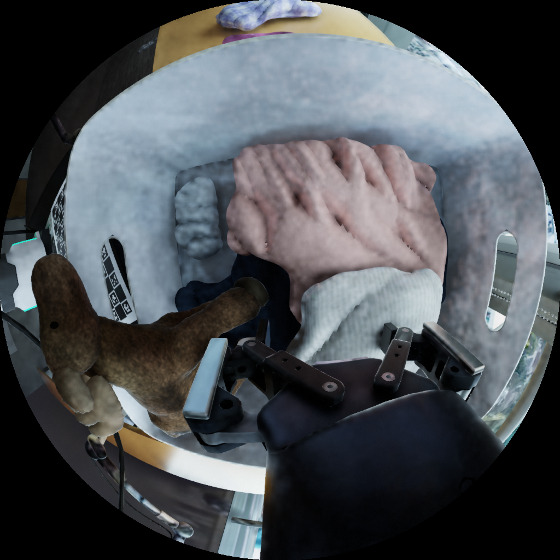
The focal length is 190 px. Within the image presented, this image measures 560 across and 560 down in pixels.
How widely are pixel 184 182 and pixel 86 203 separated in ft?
0.461

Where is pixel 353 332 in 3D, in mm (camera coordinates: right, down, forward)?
(54, 38, 131)

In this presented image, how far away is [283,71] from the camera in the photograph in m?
0.066

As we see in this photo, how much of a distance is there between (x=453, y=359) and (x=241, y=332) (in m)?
0.196

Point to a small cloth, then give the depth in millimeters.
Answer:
[196, 195], 185 millimeters

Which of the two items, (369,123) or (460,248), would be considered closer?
(369,123)

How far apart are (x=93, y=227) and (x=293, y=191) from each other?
17.2 centimetres

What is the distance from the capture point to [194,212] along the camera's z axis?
0.188 metres

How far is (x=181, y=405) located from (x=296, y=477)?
0.414 feet

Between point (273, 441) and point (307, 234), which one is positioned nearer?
point (273, 441)

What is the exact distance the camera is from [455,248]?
0.170m

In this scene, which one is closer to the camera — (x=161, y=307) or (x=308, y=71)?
(x=308, y=71)

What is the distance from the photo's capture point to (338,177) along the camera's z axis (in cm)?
12.4

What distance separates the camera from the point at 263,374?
0.369 feet

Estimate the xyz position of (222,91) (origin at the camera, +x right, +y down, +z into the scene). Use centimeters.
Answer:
(-3.8, -12.4, 8.0)

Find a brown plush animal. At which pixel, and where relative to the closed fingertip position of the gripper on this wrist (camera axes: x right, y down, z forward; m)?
[76,337], offset (-0.141, -0.006, -0.110)

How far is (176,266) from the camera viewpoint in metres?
0.227

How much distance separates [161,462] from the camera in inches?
20.56

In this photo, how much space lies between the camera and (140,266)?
6.46 inches
